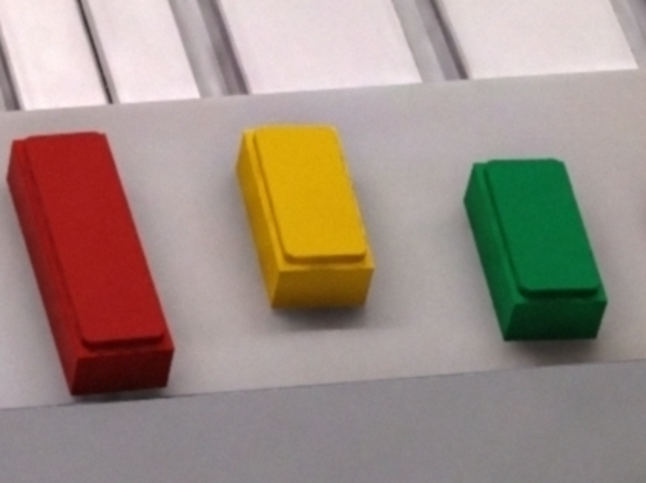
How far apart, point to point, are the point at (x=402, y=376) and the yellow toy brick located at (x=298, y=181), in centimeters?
Measured point to point, the point at (x=402, y=376) and the yellow toy brick located at (x=298, y=181) are 3.7 centimetres apart.
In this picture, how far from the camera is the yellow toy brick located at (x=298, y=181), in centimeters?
From where the picture was taken, the yellow toy brick located at (x=298, y=181) is about 66.4 centimetres away.
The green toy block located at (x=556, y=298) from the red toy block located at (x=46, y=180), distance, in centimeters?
The actual distance between the green toy block located at (x=556, y=298) and the red toy block located at (x=46, y=180) is close to 8.4 centimetres.
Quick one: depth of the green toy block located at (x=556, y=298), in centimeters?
The green toy block located at (x=556, y=298) lies at roughly 65.8 centimetres from the camera.
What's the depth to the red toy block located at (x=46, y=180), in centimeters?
The red toy block located at (x=46, y=180) appears at a camera distance of 65.5 centimetres.
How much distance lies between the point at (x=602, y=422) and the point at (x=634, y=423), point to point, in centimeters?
Between the point at (x=602, y=422) and the point at (x=634, y=423), the distance is 0.5 centimetres.
